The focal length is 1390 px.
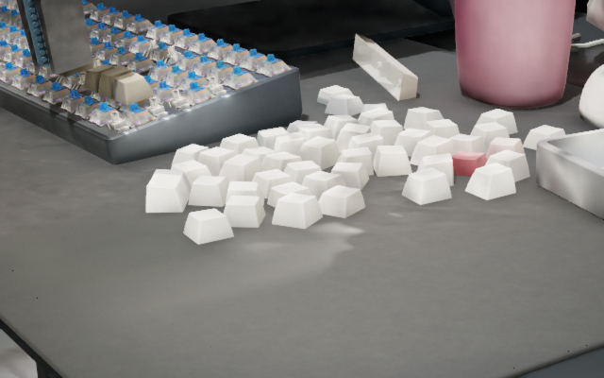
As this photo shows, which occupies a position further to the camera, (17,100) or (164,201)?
(17,100)

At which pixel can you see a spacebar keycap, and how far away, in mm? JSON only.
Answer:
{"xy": [366, 48], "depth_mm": 959}

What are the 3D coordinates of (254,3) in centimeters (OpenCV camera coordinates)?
(-3.9, -15.4, 114.9)

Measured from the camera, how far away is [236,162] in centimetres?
72.3

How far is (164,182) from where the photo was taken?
2.259ft

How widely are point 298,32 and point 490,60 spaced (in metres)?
0.239

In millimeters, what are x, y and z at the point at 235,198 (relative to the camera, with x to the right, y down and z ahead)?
(-32, 5, 665)

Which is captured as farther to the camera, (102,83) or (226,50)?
(226,50)

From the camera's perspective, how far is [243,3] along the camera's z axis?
115.1 cm

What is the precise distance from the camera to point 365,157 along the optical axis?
0.722 metres

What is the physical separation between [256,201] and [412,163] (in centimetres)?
11.3

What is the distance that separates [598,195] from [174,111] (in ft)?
0.824

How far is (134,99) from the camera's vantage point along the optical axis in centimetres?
77.8

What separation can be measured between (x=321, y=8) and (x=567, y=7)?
33.7cm

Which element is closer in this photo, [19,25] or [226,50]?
[226,50]

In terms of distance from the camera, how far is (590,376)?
501 millimetres

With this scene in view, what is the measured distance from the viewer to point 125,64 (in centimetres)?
87.4

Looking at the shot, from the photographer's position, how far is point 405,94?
2.821ft
